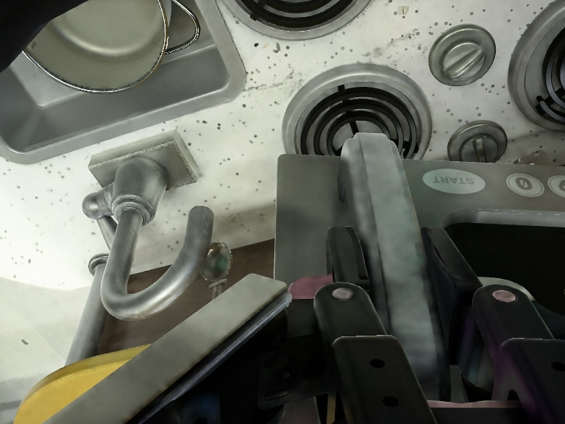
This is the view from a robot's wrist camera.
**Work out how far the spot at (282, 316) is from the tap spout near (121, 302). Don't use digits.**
three hundred ten millimetres

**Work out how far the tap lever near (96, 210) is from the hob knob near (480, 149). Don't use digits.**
three hundred forty-nine millimetres

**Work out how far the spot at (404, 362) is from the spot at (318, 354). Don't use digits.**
twenty-nine millimetres

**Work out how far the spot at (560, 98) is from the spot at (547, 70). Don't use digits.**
thirty-two millimetres

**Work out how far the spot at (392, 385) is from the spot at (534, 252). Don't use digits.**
one hundred forty-one millimetres

